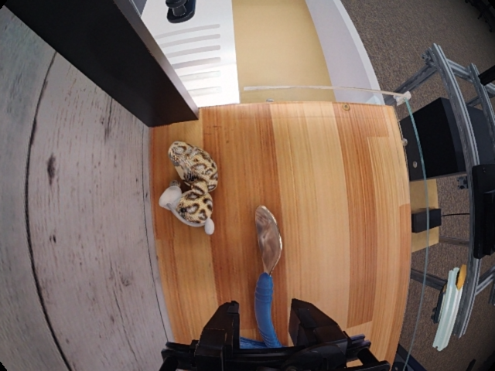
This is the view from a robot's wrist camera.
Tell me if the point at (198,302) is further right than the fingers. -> no
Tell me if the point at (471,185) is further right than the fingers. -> yes
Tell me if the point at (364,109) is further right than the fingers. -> yes
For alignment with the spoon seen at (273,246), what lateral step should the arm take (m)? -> right: 0.008
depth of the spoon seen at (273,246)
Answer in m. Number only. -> 0.144
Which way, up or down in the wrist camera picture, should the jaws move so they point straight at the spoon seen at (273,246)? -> up
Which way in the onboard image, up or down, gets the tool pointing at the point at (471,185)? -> up
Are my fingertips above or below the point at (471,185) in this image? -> below
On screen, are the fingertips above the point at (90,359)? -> yes
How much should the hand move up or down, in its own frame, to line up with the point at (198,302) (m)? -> down: 0.013
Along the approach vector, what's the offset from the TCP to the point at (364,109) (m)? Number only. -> 0.045
